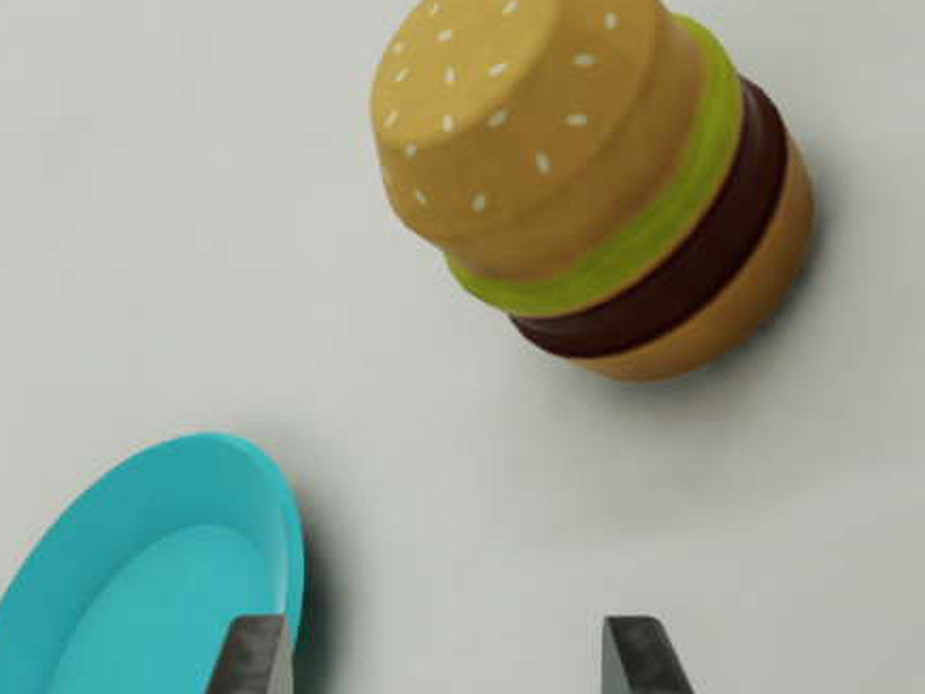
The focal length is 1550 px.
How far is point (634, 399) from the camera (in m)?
0.247
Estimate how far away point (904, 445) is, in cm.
20.9
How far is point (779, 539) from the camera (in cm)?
21.5
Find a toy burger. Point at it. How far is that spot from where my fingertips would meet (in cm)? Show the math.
Where the fingertips would meet: pixel (446, 691), depth ≈ 18.2 cm
Toy burger: pixel (558, 124), depth ≈ 20.7 cm
Ahead = object depth - fingertip depth = 20.7 - 18.2 = 2.5 cm
Right of the fingertips ≈ 1.5 cm
Down from the fingertips ≈ -7.0 cm
Distance = √(ahead² + right² + down²) = √(2.5² + 1.5² + (-7.0)²) = 7.6 cm
